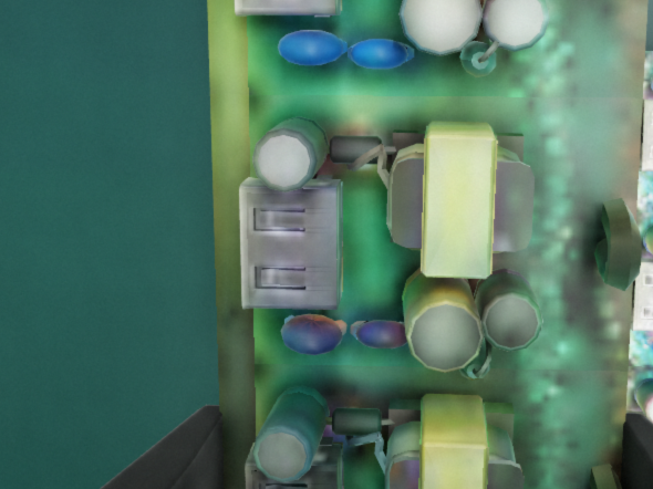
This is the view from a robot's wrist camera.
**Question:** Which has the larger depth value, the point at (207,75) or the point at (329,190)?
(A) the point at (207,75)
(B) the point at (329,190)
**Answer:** (A) the point at (207,75)

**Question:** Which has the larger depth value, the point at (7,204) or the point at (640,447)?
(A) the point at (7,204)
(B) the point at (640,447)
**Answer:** (A) the point at (7,204)

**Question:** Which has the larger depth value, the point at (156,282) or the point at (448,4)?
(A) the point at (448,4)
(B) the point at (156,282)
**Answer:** (B) the point at (156,282)

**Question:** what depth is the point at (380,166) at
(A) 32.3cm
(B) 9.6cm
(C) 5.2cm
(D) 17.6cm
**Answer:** (B) 9.6cm

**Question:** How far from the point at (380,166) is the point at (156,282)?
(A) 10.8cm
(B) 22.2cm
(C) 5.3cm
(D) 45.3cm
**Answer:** (A) 10.8cm

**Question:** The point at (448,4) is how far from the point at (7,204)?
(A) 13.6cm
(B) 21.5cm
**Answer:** (A) 13.6cm

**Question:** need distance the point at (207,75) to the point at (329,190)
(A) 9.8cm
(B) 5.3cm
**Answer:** (A) 9.8cm

